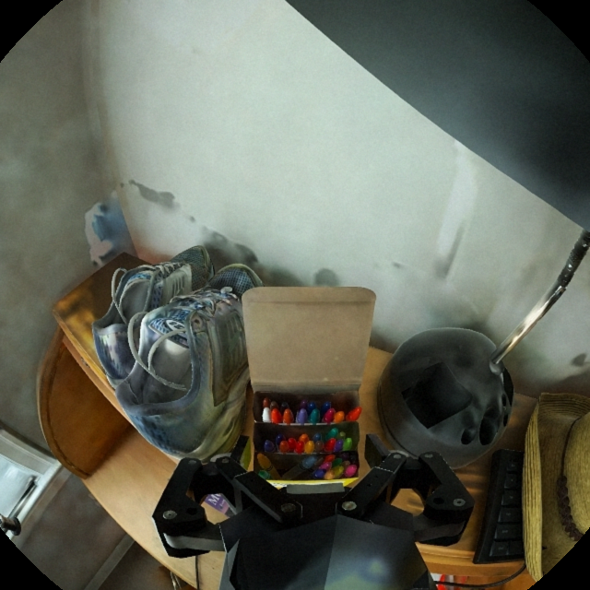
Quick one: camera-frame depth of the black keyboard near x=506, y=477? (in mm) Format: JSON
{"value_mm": 157}
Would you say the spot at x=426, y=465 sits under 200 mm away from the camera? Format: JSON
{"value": true}
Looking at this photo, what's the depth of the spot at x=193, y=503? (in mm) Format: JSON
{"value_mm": 82}
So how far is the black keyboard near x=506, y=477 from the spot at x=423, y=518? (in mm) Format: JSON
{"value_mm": 204}
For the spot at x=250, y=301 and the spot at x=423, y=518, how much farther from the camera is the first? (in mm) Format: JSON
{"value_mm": 64}
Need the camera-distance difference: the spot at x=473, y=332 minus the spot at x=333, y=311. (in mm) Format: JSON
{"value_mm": 95}
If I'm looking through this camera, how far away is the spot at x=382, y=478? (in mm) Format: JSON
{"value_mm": 99}
